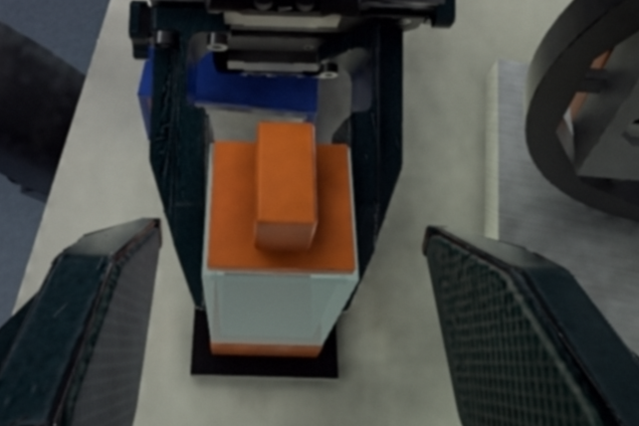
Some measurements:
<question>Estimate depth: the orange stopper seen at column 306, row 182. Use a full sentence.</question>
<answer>The estimated depth of the orange stopper seen at column 306, row 182 from the camera is 11.6 cm.</answer>
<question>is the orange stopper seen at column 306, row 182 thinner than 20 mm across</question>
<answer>no</answer>
